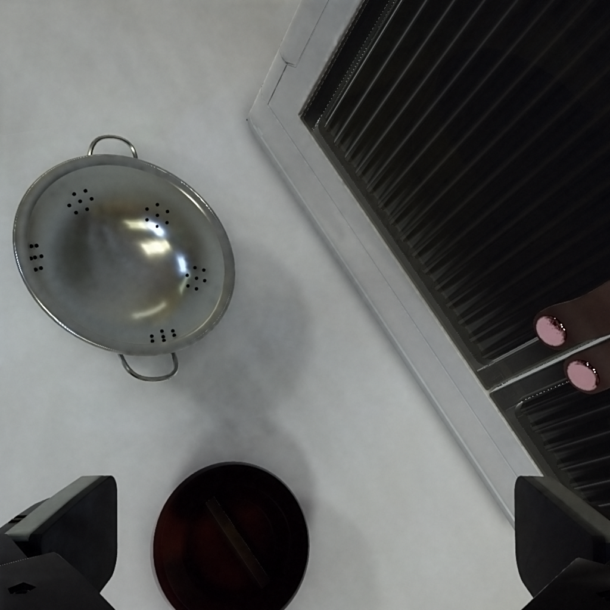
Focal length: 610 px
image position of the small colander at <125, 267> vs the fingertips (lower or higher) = higher
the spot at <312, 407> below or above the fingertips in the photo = above
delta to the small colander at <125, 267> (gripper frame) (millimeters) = left by 93, up by 66 and forward by 169
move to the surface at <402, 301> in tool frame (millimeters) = right by 56, up by 49 and forward by 219
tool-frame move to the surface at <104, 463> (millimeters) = left by 98, down by 29 and forward by 151
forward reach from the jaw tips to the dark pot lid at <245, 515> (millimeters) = 124
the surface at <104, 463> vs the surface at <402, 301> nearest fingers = surface at <104, 463>
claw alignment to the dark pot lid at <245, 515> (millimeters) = left by 28 and down by 45
